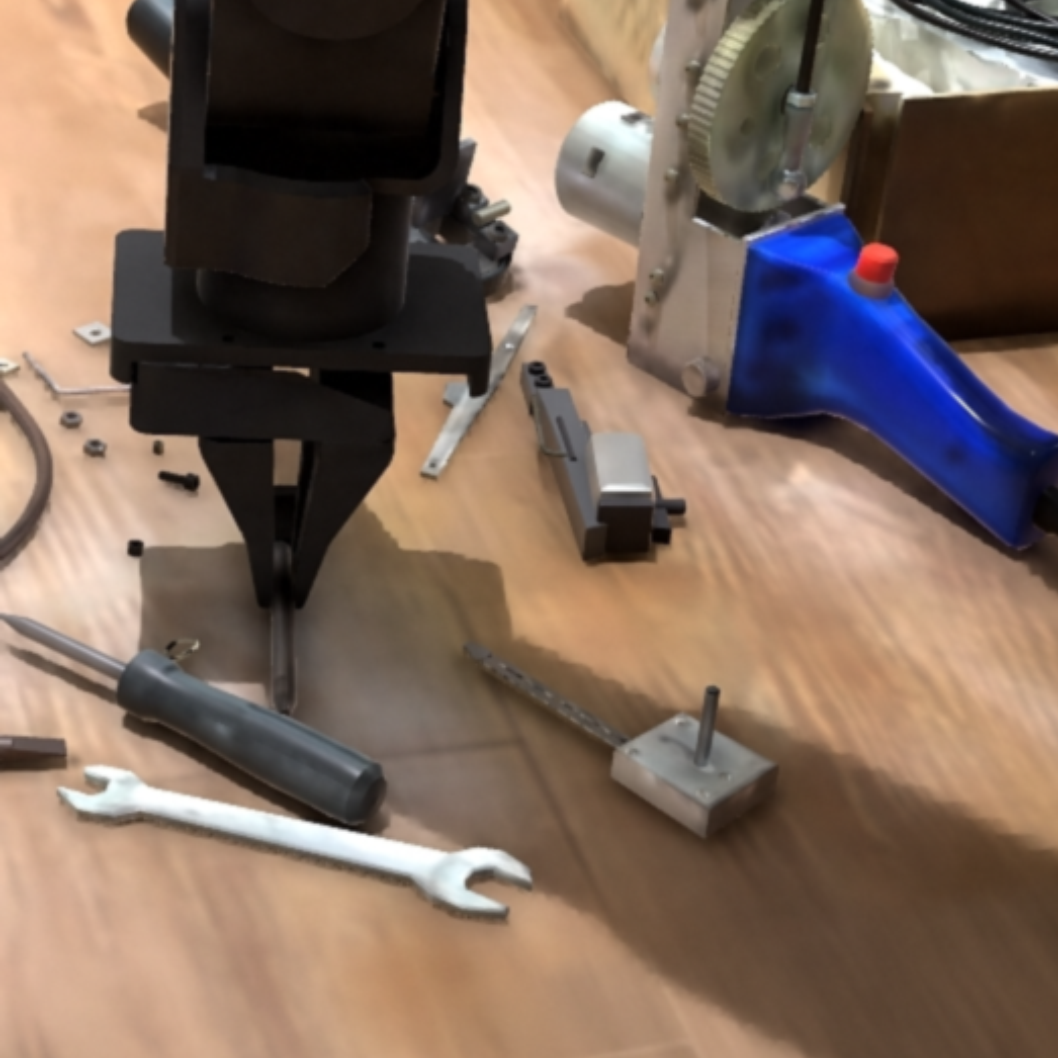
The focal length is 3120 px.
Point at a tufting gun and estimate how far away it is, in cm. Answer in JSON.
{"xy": [729, 98], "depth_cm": 97.6}
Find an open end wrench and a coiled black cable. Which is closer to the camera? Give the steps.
Open end wrench: at (229, 822), depth: about 81.4 cm
Coiled black cable: at (990, 25), depth: about 109.4 cm
Comparison: 81.4 < 109.4
Answer: open end wrench
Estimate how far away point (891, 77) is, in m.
1.08
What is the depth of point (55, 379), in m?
1.00
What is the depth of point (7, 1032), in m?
0.74
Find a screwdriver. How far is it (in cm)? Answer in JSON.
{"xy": [328, 781], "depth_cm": 81.6}
